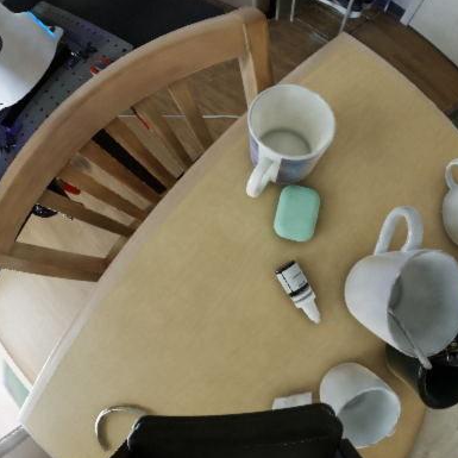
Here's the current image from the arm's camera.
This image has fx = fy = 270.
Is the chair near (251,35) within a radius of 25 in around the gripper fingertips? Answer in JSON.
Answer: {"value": true}
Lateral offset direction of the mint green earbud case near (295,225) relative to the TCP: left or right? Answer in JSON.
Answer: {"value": "right"}
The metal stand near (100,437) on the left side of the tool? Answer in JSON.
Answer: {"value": true}
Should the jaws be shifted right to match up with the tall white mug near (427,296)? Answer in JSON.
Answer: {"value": true}
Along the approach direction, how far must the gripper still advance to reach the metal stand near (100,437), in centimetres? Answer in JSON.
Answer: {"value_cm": 23.6}
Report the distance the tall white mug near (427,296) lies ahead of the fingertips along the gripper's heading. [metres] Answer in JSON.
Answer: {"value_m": 0.128}
